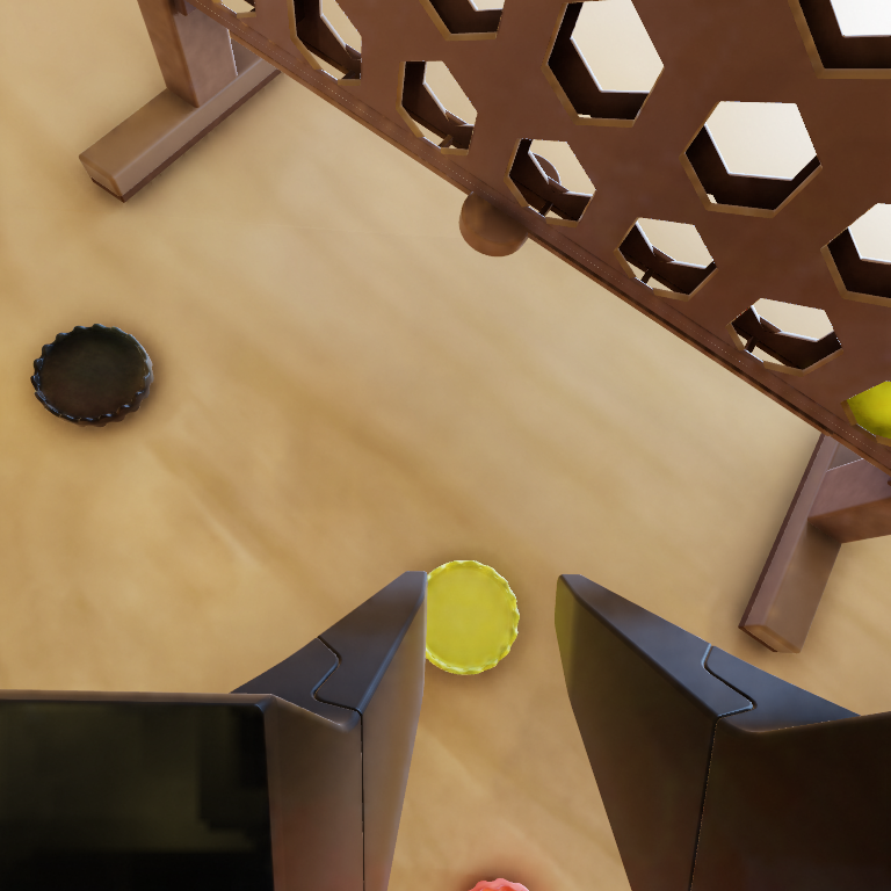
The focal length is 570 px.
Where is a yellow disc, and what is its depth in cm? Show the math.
Pixel: (477, 608)
Edge pixels: (471, 673), (474, 560)
Apparent span = √((474 − 471)² + (673 − 560)²) = 113 px
Real span ≈ 3.2 cm
Distance = focal length × real span / apparent span = 570 × 3.2 / 113 = 16.1 cm
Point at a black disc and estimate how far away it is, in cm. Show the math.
Pixel: (93, 382)
Edge pixels: (49, 411), (136, 340)
Apparent span = √((136 − 49)² + (411 − 340)²) = 112 px
Real span ≈ 3.2 cm
Distance = focal length × real span / apparent span = 570 × 3.2 / 112 = 16.3 cm
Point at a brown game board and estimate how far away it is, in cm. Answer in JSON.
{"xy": [675, 149], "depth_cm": 11.8}
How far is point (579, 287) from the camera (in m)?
0.22
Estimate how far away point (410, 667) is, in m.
0.08
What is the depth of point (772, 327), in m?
0.15
